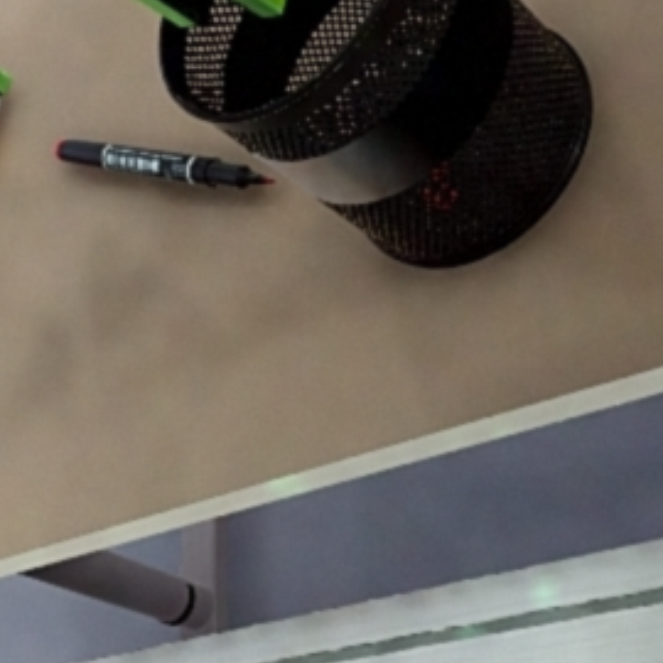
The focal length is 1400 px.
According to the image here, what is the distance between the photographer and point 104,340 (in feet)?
1.695

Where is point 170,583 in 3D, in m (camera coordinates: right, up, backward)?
(-0.178, -0.279, -1.525)

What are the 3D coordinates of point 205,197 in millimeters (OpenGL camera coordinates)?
(-46, 49, -512)

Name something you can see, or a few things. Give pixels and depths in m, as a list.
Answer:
- black mesh pen holder (504,72): 0.386 m

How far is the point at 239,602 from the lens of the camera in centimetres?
160.4

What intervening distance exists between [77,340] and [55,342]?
13 mm

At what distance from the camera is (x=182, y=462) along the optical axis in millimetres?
468

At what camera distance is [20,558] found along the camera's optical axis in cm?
51.0

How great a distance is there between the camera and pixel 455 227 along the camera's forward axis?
0.412 metres

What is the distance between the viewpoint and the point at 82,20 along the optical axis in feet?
1.979

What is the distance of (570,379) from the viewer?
39.1 cm

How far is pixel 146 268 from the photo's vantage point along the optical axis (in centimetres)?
51.7
